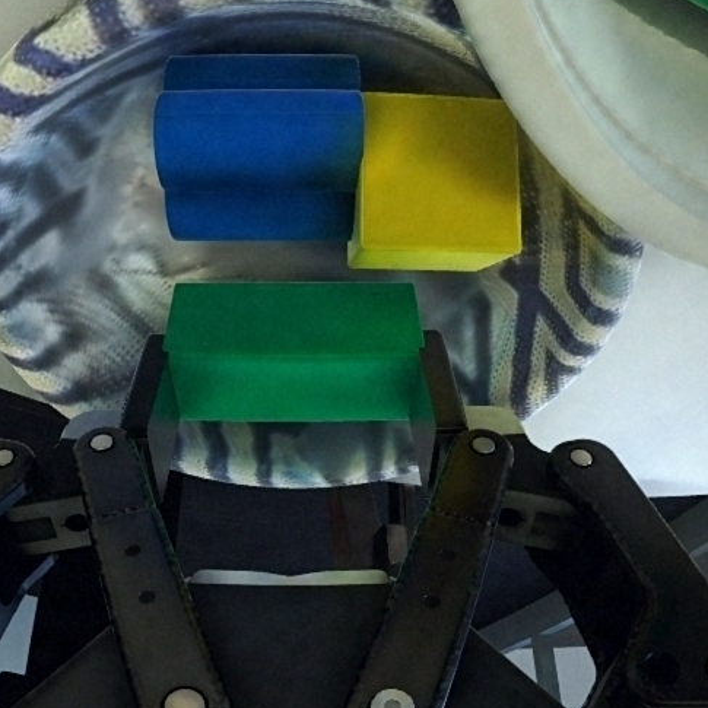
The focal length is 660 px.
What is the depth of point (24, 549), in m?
0.114
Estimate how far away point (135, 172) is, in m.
0.155
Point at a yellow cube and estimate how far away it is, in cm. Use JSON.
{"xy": [441, 221], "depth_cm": 11.5}
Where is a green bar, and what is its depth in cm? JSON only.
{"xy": [323, 368], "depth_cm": 14.8}
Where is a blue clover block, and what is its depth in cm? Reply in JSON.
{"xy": [247, 164], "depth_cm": 11.6}
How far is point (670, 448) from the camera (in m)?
0.255
